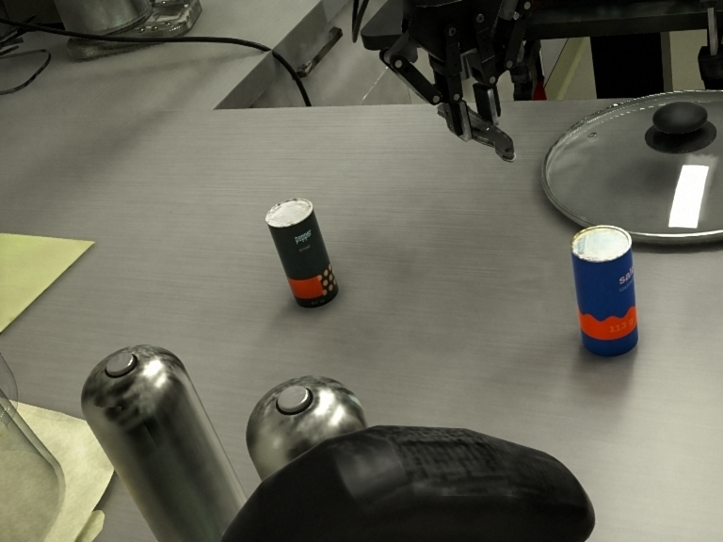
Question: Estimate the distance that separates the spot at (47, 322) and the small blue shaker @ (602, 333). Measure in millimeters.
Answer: 519 millimetres

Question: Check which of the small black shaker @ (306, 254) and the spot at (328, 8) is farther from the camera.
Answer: the spot at (328, 8)

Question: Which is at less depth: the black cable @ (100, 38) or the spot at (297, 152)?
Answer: the spot at (297, 152)

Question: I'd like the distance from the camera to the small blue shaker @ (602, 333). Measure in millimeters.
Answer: 623 millimetres

